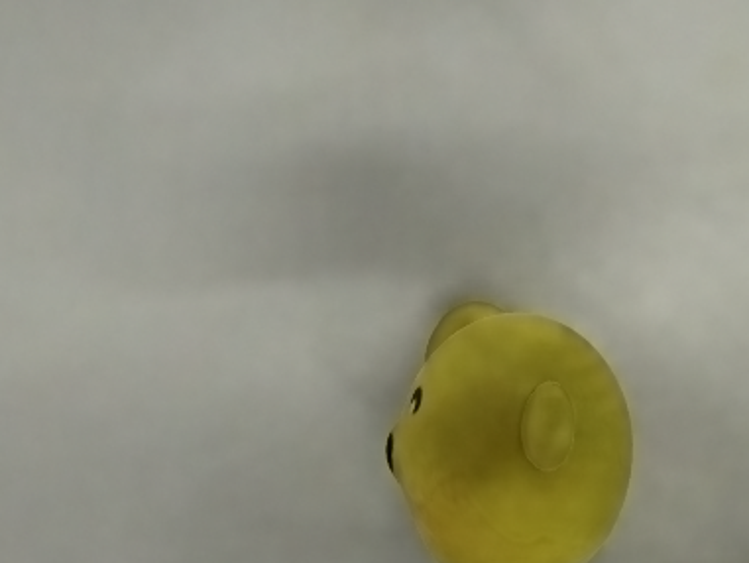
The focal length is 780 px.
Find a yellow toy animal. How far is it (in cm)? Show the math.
Position in the image: (508, 477)
Opposite edges: (391, 430), (614, 524)
Span in pixels = sqrt((614 - 391)**2 + (524 - 430)**2) = 242 px
Actual span ~ 3.8 cm
Distance from the camera = focal length * actual span / span in pixels = 780 * 3.8 / 242 = 12.2 cm
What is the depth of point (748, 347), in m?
0.186
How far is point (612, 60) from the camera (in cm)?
17.4
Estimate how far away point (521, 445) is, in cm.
11.1
